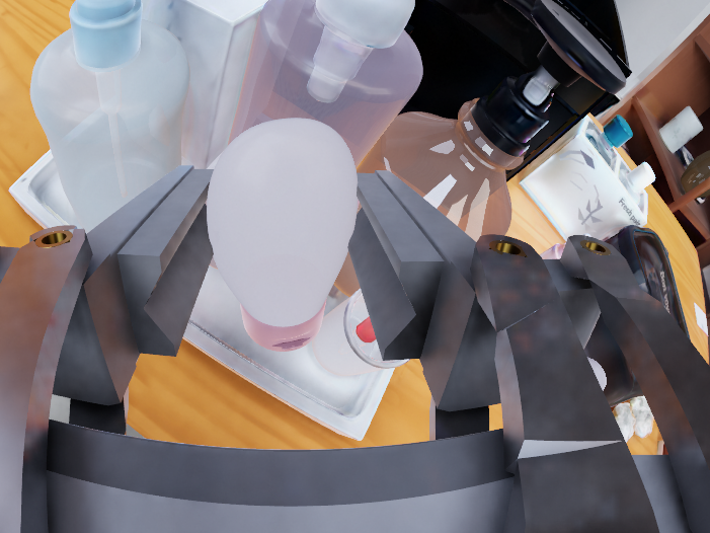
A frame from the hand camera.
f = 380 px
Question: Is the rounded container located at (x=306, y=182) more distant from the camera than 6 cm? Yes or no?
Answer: Yes.

